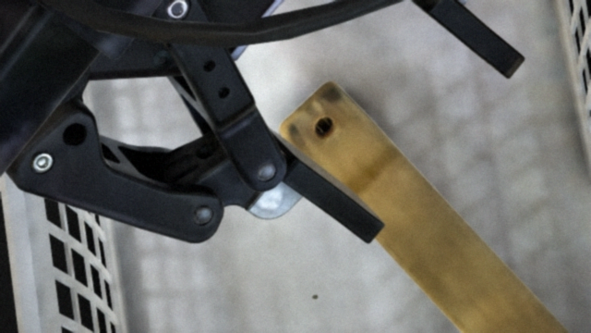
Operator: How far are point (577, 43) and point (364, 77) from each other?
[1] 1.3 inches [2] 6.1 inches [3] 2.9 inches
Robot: [3]
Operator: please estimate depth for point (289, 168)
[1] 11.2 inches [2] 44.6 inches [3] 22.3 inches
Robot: [3]
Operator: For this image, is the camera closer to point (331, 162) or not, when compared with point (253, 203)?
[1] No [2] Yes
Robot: [1]
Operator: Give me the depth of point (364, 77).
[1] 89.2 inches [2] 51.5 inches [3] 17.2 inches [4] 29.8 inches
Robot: [4]
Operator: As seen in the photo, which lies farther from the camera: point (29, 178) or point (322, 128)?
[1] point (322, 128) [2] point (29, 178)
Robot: [1]
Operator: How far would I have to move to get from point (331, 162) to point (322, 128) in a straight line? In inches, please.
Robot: 0.8 inches
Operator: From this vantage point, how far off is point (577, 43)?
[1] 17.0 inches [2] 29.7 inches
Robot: [2]
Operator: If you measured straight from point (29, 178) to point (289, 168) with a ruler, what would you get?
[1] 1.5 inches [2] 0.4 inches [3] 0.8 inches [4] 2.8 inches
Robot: [4]
